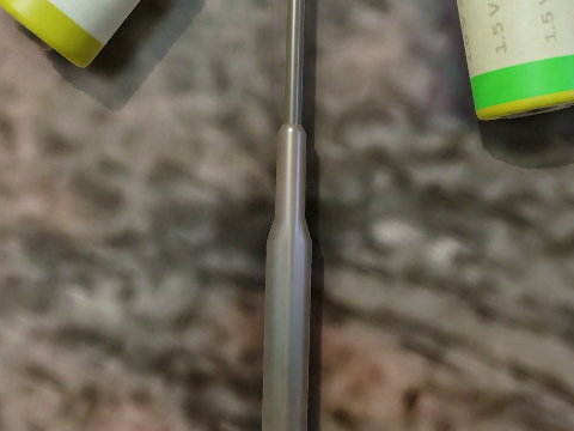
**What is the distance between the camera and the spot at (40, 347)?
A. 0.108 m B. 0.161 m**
A. 0.108 m

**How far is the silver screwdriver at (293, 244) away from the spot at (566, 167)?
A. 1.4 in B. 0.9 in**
A. 1.4 in

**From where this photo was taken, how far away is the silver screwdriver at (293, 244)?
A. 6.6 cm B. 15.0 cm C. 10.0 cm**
C. 10.0 cm

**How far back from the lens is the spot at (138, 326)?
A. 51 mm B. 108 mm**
B. 108 mm

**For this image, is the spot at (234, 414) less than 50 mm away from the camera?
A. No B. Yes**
A. No

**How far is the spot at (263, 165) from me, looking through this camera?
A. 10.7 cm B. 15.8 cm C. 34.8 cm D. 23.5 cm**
A. 10.7 cm

